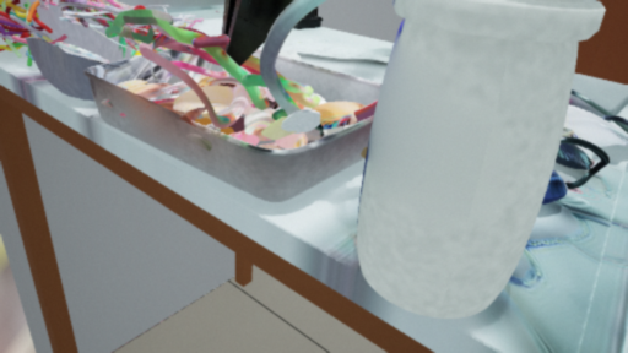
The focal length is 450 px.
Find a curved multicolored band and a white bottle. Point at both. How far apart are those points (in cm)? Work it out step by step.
Curved multicolored band: pixel (269, 45), depth ≈ 26.1 cm
White bottle: pixel (432, 142), depth ≈ 17.4 cm
Offset across the image ≈ 9.5 cm
Depth offset = 26.1 − 17.4 = 8.7 cm
Straight-line distance = √(offset across the image² + depth offset²) = √(9.5² + 8.7²) = 12.9 cm
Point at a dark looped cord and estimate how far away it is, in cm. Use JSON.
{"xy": [600, 153], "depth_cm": 30.3}
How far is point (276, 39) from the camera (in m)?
0.256
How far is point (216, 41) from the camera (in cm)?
29.1
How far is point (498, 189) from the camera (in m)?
0.176
